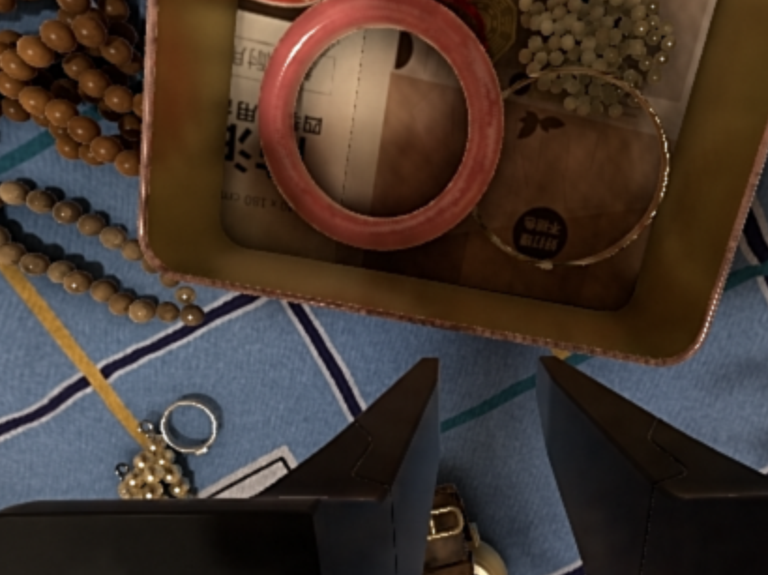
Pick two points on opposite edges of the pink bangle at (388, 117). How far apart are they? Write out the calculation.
True size ≈ 7.6 cm
Opposite edges: (258, 117), (503, 117)
Size in pixels = 503 - 258 = 245 px
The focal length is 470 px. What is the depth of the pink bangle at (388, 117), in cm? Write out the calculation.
Distance = focal length · true size / size in pixels = 470 · 7.6 / 245 = 14.6 cm
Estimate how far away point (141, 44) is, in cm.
15.6
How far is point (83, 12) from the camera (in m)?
0.138
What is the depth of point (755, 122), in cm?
12.1
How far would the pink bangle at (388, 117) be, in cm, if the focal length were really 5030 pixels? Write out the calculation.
Distance = focal length · true size / size in pixels = 5030 · 7.6 / 245 = 156.0 cm
